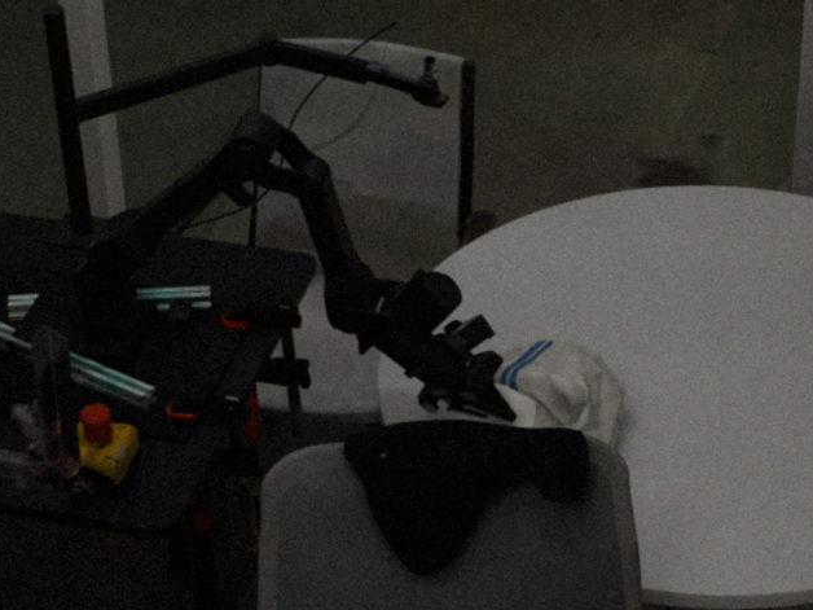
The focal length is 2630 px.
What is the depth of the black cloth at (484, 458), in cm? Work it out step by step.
Real span ≈ 22.3 cm
Edges: (372, 514), (547, 427)
Span in pixels = sqrt((547 - 372)^2 + (514 - 427)^2) = 195 px
Distance = focal length * real span / span in pixels = 2630 * 22.3 / 195 = 300.8 cm
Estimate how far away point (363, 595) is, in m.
3.043
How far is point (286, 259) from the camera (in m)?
3.595
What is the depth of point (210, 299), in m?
3.477
